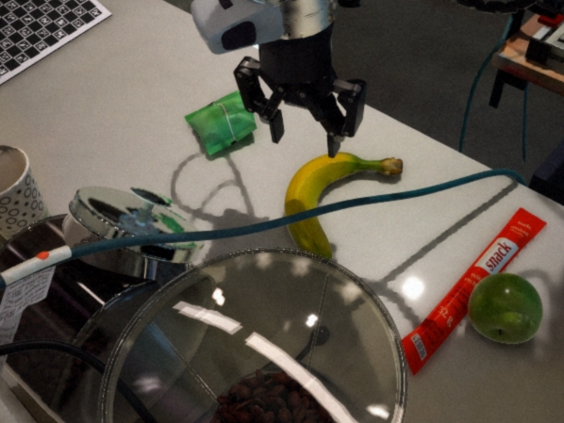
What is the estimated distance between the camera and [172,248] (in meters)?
0.51

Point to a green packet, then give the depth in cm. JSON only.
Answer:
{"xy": [234, 125], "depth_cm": 81.7}

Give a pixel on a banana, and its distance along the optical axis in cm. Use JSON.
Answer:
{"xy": [326, 167], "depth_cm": 74.2}

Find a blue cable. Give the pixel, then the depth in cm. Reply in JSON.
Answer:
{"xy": [268, 225], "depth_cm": 52.3}

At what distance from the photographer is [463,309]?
62.7cm

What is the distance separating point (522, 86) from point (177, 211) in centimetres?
68.4

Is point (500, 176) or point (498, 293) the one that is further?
point (500, 176)

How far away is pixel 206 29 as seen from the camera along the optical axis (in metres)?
0.50

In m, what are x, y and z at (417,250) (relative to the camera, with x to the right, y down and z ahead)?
(0.162, 0.046, 0.689)

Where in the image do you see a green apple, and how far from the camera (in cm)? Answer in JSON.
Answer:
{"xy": [519, 306], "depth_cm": 55.7}

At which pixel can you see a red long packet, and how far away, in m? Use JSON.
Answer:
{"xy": [430, 336], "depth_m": 0.606}

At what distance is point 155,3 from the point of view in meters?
1.07

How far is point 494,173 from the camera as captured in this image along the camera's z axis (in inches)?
27.51

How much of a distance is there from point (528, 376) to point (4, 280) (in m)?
0.49

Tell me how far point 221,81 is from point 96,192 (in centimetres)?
41.6

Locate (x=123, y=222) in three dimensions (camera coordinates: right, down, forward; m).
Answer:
(-0.139, 0.010, 0.505)

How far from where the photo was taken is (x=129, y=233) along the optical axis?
49.1cm

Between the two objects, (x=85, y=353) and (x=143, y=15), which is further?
(x=143, y=15)

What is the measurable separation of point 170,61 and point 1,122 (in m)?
0.28

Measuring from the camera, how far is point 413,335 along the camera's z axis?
2.002ft

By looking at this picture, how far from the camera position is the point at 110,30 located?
3.371 ft

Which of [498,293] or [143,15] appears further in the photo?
[143,15]
